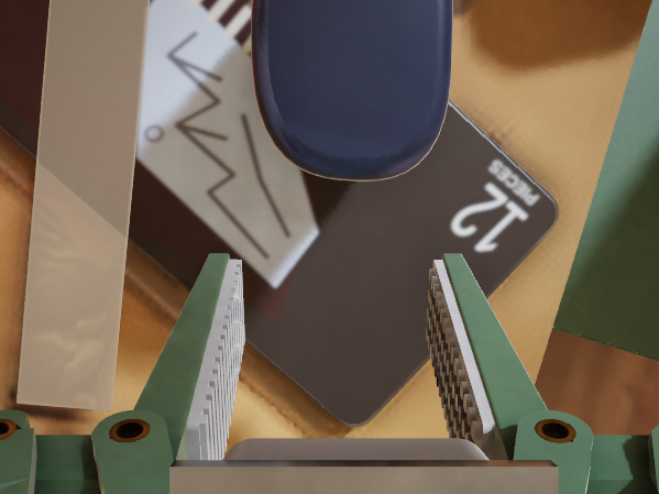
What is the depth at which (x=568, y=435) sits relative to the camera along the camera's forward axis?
0.414 ft

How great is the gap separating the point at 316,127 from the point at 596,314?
0.65m

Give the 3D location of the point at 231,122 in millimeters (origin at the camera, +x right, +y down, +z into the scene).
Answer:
(-30, -38, 260)

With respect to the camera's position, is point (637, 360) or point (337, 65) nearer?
point (337, 65)

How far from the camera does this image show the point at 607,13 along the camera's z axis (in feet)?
0.88

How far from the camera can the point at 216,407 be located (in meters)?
0.15

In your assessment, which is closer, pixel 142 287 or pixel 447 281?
pixel 447 281

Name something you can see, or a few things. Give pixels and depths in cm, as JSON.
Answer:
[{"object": "long ruler", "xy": [87, 198], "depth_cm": 26.1}]

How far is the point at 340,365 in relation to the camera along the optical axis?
272 mm

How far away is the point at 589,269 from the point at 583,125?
1.734 ft

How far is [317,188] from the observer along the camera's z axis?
0.864ft

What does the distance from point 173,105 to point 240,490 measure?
0.698 ft

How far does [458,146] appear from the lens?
10.30 inches

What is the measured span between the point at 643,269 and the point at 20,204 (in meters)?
0.63

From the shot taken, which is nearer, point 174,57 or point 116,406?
point 174,57

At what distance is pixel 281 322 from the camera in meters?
0.27

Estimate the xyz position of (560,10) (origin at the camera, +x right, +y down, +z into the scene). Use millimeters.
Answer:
(73, -75, 269)

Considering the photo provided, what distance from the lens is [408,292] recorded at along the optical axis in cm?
26.9
